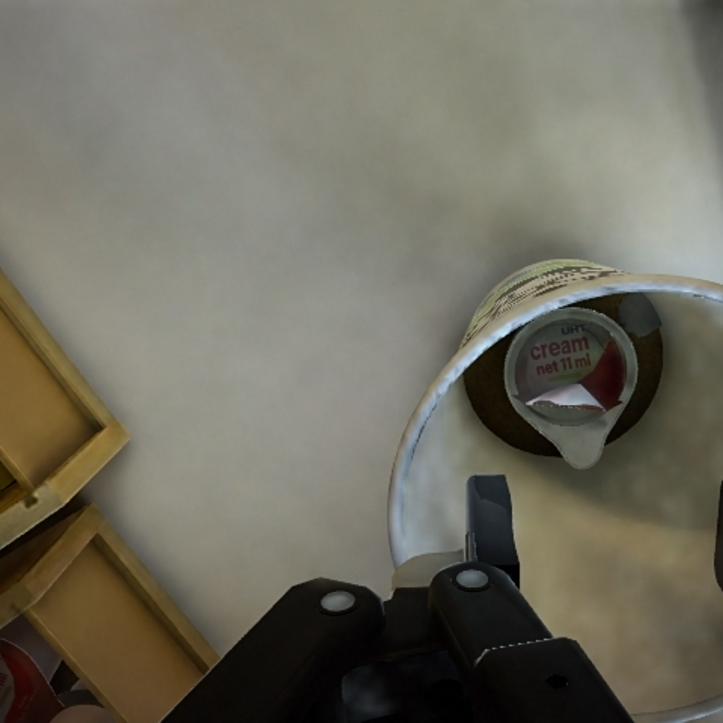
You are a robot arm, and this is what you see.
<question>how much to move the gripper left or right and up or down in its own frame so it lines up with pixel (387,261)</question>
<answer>left 4.9 cm, up 3.4 cm</answer>
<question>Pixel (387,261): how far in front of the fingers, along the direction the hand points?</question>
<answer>10.3 cm</answer>
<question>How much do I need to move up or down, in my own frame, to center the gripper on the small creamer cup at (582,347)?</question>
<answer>up 1.4 cm</answer>
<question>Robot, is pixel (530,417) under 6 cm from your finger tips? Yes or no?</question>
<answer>no</answer>
